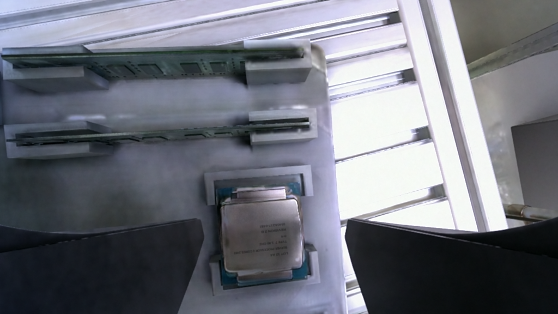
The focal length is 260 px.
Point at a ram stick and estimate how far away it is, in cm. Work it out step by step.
Location: (154, 136)
Opposite edges: (22, 143), (306, 127)
Apparent span = √((306 - 22)² + (143 - 127)²) = 284 px
Actual span ≈ 13.2 cm
Depth = focal length × actual span / apparent span = 260 × 13.2 / 284 = 12.1 cm
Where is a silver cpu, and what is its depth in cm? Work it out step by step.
Location: (245, 233)
Opposite edges: (257, 185), (265, 284)
Apparent span = √((265 - 257)² + (284 - 185)²) = 99 px
Actual span ≈ 5.2 cm
Depth = focal length × actual span / apparent span = 260 × 5.2 / 99 = 13.7 cm
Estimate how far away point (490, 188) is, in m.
0.17
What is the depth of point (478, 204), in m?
0.18
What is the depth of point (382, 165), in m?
0.17
